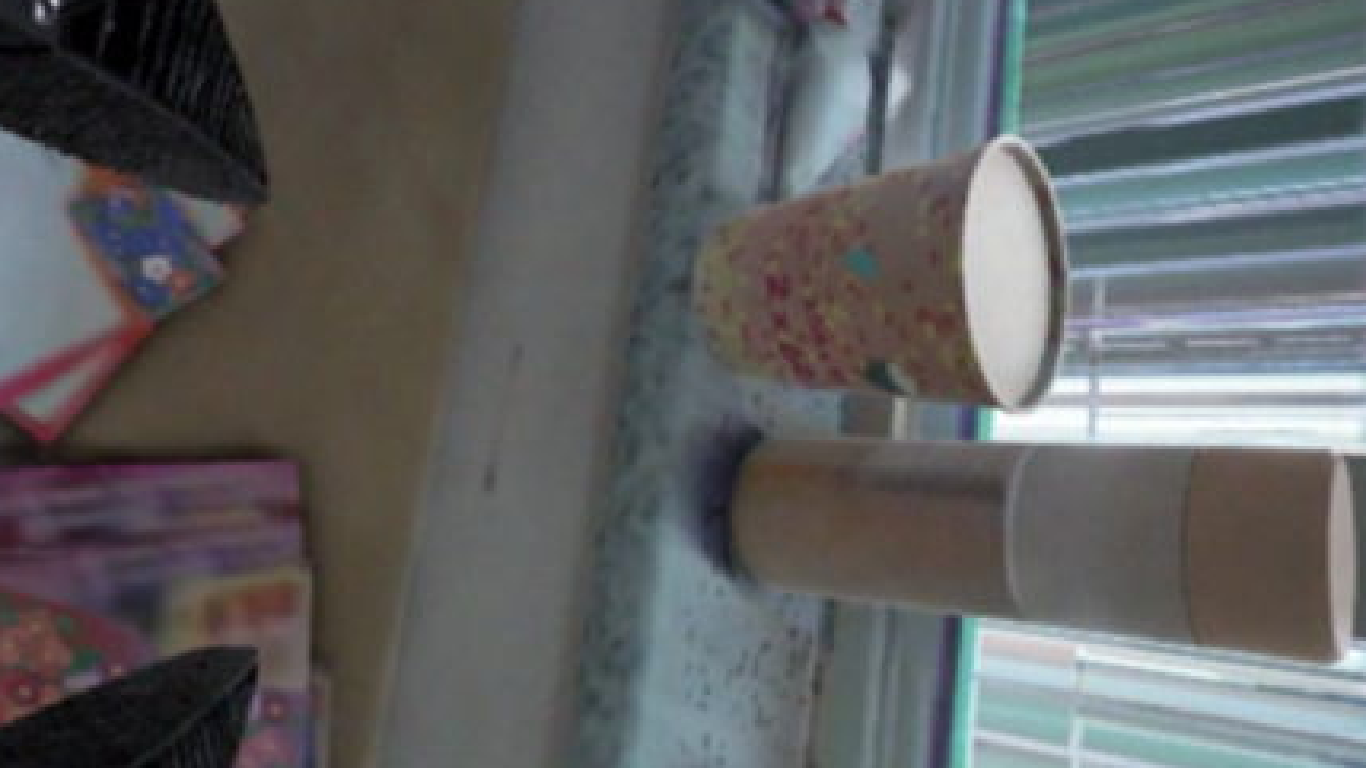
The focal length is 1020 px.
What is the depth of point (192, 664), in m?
0.169
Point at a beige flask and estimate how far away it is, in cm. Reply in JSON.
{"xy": [1100, 568], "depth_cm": 31.0}
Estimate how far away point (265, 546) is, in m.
0.426
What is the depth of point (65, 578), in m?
0.366
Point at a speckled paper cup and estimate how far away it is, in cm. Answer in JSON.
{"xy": [940, 297], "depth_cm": 31.2}
